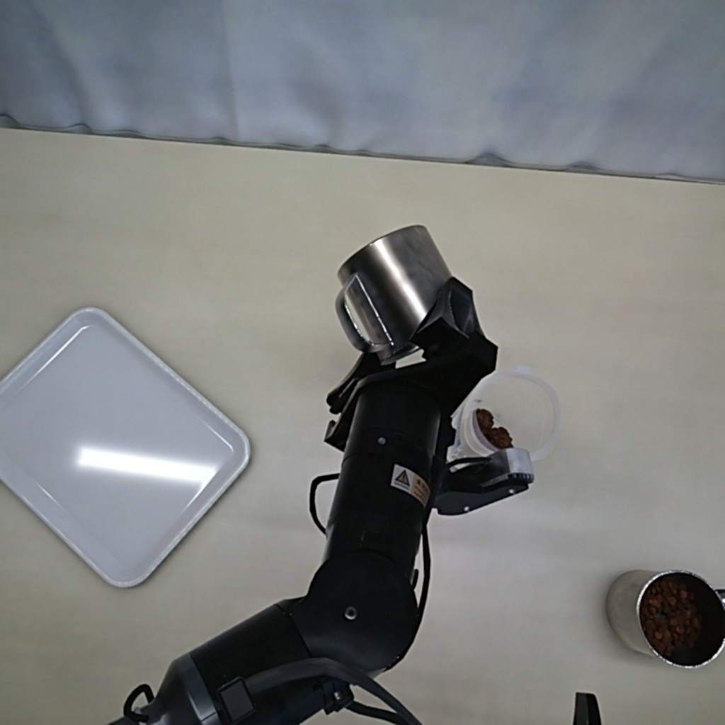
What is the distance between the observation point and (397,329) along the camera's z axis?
453mm

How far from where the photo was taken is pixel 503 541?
2.178 ft

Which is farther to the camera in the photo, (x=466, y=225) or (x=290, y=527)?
(x=466, y=225)

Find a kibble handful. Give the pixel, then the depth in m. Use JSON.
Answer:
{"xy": [684, 614], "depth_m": 0.606}

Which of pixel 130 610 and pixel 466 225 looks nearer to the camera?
pixel 130 610

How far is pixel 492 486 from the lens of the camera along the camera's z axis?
1.361 feet

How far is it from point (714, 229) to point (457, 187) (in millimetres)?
318

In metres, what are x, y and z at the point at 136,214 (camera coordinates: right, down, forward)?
(-0.267, -0.175, 0.753)

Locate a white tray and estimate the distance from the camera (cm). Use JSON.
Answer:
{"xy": [67, 449], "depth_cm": 66.9}

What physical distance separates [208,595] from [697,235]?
2.288 ft

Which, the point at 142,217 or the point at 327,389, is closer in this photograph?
the point at 327,389

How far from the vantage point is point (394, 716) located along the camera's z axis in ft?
1.100

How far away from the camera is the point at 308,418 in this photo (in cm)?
69.3

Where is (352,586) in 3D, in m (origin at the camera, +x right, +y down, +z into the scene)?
(-0.005, 0.115, 0.326)

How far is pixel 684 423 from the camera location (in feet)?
2.321

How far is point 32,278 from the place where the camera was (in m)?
0.725

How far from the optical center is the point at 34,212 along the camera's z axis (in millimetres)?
749

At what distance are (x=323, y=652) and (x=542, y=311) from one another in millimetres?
527
